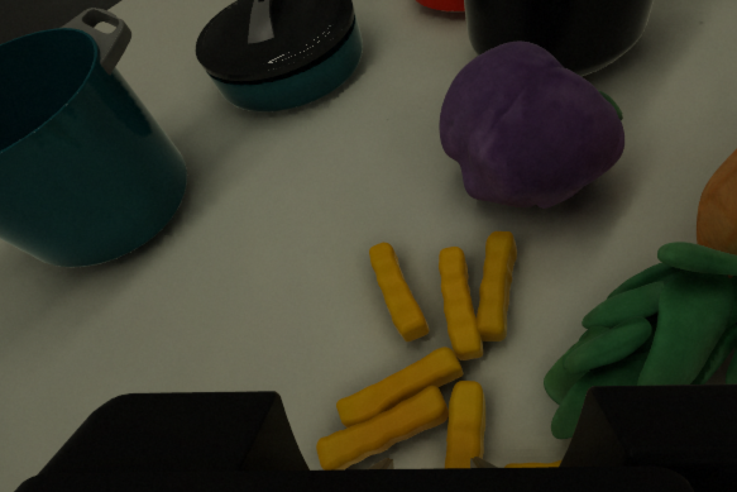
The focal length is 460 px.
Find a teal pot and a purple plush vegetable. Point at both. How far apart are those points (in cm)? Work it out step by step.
Teal pot: pixel (15, 177), depth ≈ 20.9 cm
Purple plush vegetable: pixel (492, 111), depth ≈ 19.3 cm
Difference in the image plane ≈ 21.4 cm
Depth difference = 20.9 - 19.3 = 1.6 cm
Straight-line distance = √(difference in the image plane² + depth difference²) = √(21.4² + 1.6²) = 21.5 cm
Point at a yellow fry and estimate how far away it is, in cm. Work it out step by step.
Pixel: (473, 429)
Edge pixels: (449, 423), (485, 425)
Apparent span = √((485 - 449)² + (425 - 423)²) = 36 px
Real span ≈ 1.4 cm
Depth = focal length · real span / apparent span = 460 · 1.4 / 36 = 17.9 cm
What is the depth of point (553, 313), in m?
0.199
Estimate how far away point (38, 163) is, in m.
0.210
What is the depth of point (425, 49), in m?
0.323
